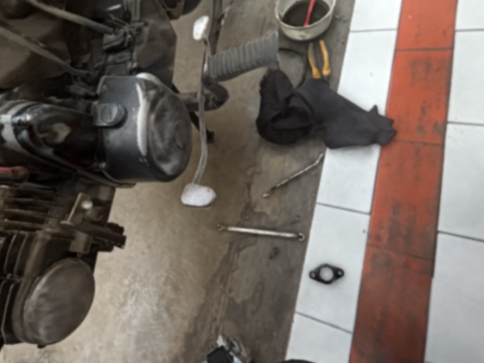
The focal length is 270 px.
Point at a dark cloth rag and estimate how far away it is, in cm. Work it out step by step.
Position in the image: (347, 124)
Opposite edges: (261, 98), (389, 141)
Apparent size = √((389 − 261)² + (141 − 98)²) = 135 px
Real size ≈ 27.9 cm
Depth = focal length × real size / apparent size = 270 × 27.9 / 135 = 55.8 cm
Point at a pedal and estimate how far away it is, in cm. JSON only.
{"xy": [196, 194], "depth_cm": 34.4}
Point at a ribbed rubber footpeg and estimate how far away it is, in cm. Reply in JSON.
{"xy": [228, 63], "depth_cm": 34.0}
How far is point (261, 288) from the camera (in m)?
0.574
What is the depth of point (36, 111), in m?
0.250
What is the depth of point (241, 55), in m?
0.330
